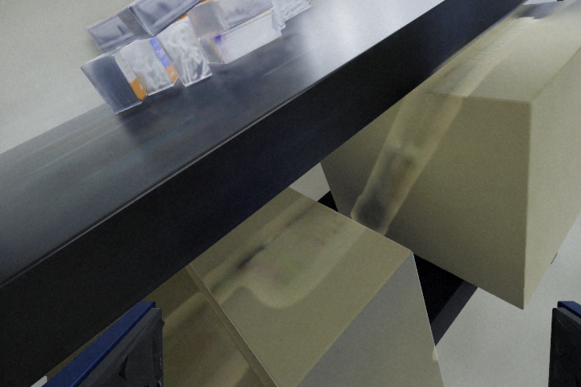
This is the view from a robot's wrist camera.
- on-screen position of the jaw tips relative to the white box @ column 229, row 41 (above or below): Below.
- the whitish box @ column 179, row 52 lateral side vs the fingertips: Left.
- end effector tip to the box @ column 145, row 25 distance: 35.6 cm.
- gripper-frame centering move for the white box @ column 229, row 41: Left 10.0 cm; up 16.6 cm.
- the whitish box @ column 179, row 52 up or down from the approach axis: Up.
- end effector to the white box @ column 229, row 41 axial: 30.3 cm.
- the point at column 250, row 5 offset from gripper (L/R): Left 7.7 cm.
